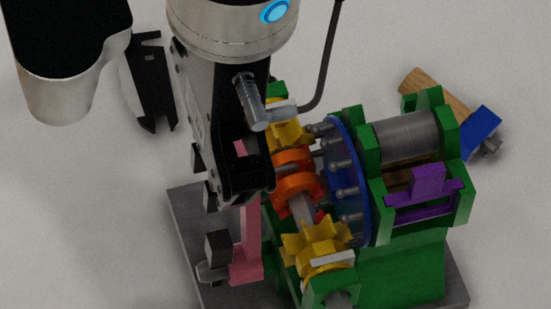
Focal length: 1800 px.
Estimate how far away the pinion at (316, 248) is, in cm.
91.2
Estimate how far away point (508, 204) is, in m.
1.034
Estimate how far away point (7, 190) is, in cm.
104.2
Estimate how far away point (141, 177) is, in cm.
104.6
